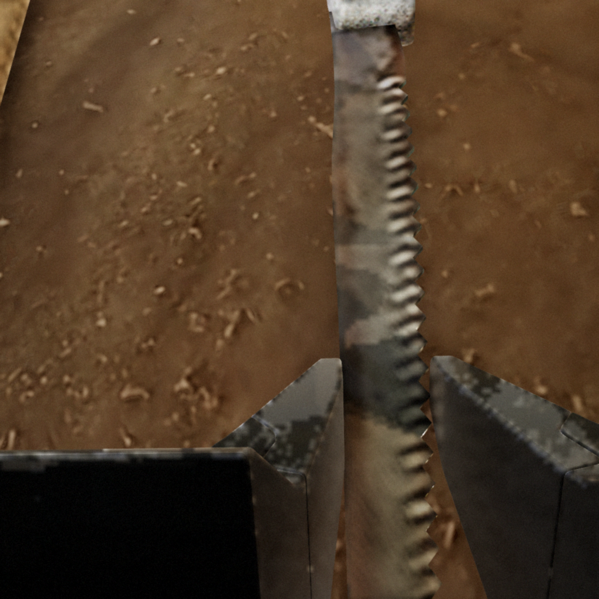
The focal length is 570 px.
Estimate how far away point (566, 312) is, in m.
0.172
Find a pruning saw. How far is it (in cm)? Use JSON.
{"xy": [373, 157], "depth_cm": 13.5}
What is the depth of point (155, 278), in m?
0.201
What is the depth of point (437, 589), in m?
0.096
